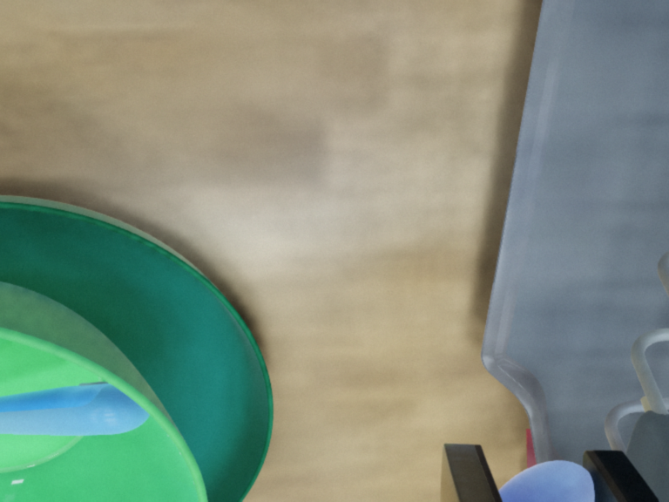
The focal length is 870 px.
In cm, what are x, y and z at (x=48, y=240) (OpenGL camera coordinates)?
(-9.5, 0.3, -28.6)

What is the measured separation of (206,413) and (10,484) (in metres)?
0.079

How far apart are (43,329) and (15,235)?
0.066m

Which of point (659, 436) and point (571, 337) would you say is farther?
point (571, 337)

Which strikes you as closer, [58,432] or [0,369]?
[58,432]

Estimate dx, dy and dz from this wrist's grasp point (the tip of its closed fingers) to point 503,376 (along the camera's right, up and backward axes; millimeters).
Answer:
(26, -1, -159)

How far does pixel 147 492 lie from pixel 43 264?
3.40 inches

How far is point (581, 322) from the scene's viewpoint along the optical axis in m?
0.317

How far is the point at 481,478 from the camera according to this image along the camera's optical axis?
0.478 feet

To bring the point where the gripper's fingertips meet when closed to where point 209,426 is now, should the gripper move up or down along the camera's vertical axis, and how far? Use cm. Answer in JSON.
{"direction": "down", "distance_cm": 2.4}

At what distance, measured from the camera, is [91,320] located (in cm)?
30.6

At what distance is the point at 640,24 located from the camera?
258 millimetres

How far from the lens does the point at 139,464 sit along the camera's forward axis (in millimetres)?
306

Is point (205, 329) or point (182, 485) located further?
point (205, 329)

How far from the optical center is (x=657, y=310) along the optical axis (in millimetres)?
317

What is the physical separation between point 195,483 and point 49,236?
0.095m

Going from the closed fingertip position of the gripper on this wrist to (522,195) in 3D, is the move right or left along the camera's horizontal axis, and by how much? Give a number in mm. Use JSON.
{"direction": "right", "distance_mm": 25}

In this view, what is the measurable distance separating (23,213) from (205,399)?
10.1 cm

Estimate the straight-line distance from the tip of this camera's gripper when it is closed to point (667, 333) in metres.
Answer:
0.135

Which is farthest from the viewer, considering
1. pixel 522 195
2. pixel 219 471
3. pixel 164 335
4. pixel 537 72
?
pixel 219 471

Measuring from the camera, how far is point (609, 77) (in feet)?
0.874

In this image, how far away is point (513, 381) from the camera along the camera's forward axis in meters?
0.323

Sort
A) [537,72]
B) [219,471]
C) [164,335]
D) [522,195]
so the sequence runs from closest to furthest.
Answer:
[537,72] → [522,195] → [164,335] → [219,471]

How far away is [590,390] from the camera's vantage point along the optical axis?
33.5 centimetres

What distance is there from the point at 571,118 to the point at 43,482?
9.10 inches

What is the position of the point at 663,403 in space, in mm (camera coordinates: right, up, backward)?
(93, -43, -250)

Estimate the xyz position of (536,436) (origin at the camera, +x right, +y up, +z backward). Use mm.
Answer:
(76, -70, -332)
